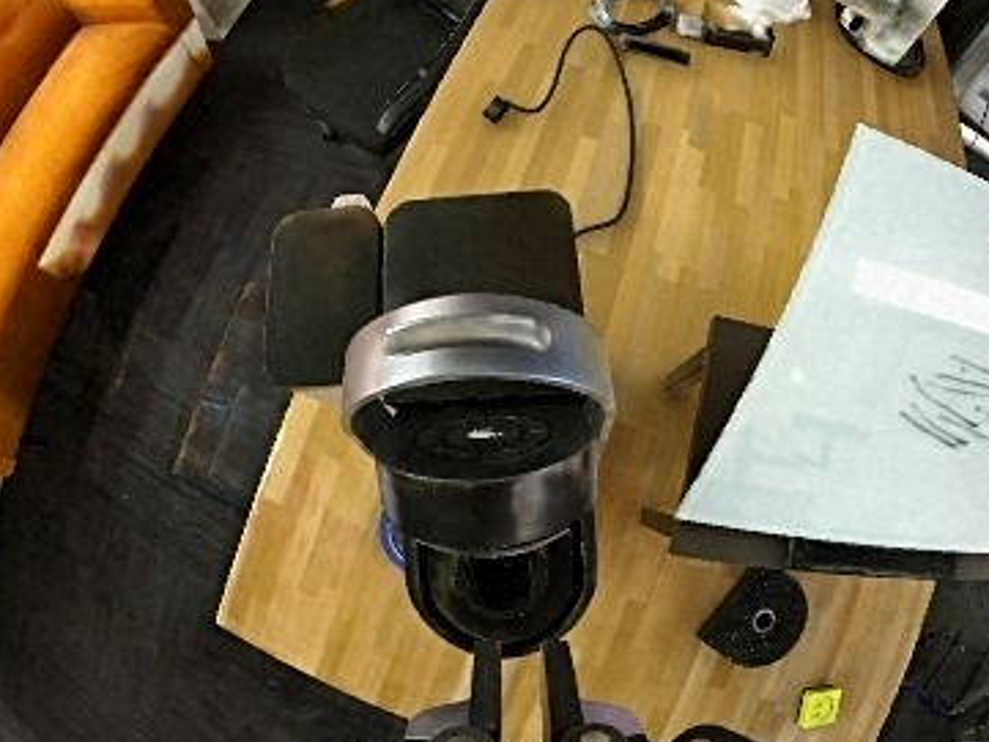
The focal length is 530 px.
Q: Camera distance of the coffee machine at column 524, row 565?
1. 20.8 cm
2. 34.2 cm
A: 2.
Q: Camera distance of the whiteboard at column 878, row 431?
1. 4.4 cm
2. 8.3 cm
3. 15.4 cm
4. 28.7 cm
A: 4.
Q: Camera distance of the surface at column 576, row 617?
1. 29.1 cm
2. 48.4 cm
A: 1.
Q: Camera distance of the surface at column 946, row 346?
1. 74.7 cm
2. 24.3 cm
3. 51.4 cm
4. 35.3 cm
A: 2.
Q: Camera distance of the surface at column 530, row 206?
1. 33.1 cm
2. 22.9 cm
A: 1.
Q: The whiteboard — left of the gripper or not?
1. Yes
2. No
A: 2.
Q: Please report the up or down distance, in the wrist camera image, between the gripper's pointing line and the whiteboard.
1. 2.9 cm up
2. 2.9 cm down
A: 1.
